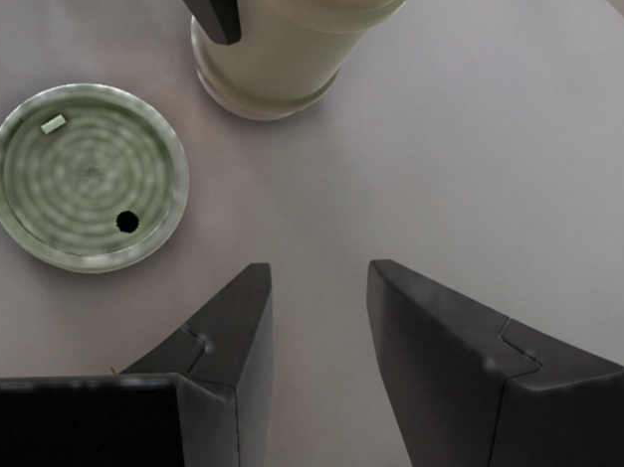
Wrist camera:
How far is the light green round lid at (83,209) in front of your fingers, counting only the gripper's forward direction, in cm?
~4.0 centimeters
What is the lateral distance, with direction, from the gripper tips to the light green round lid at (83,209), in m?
0.057 meters to the left
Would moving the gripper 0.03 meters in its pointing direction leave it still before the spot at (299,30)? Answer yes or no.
yes
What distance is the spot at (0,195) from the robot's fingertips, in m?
~0.083 meters
